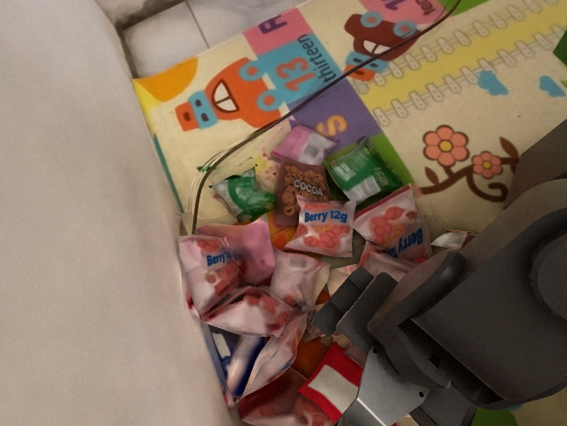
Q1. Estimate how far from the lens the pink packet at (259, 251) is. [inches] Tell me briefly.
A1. 18.0 inches, roughly.

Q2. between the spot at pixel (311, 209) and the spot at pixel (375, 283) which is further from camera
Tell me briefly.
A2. the spot at pixel (311, 209)

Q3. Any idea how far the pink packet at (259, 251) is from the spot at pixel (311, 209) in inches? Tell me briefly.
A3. About 3.7 inches, straight-line.

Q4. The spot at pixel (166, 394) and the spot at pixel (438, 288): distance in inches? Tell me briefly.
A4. I'd say 8.9 inches.

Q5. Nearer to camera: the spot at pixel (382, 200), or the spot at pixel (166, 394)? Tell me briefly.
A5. I'd say the spot at pixel (166, 394).

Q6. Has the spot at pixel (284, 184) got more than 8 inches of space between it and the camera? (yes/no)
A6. Yes.

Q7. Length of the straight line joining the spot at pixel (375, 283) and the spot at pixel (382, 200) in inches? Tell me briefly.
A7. Somewhere around 9.0 inches.

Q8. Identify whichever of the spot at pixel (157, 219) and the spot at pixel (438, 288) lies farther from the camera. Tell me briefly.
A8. Looks like the spot at pixel (157, 219).

